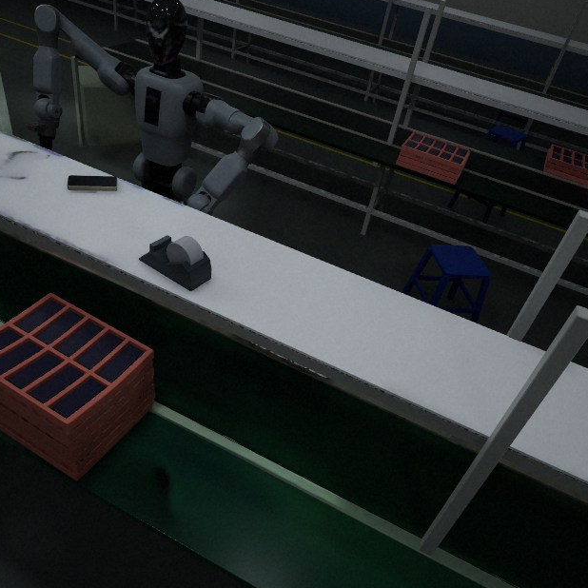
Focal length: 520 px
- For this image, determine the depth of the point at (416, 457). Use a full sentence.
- The point at (416, 457) appears at a camera distance of 1.64 m.
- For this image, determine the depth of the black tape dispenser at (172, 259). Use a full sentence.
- The black tape dispenser at (172, 259) appears at a camera distance of 1.35 m.
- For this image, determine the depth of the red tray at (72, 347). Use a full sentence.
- The red tray at (72, 347) appears at a camera distance of 1.45 m.
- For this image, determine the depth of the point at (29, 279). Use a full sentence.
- The point at (29, 279) appears at a camera distance of 1.98 m.
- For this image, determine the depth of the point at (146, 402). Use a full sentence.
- The point at (146, 402) appears at a camera distance of 1.56 m.
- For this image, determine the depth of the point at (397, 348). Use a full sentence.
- The point at (397, 348) appears at a camera distance of 1.31 m.
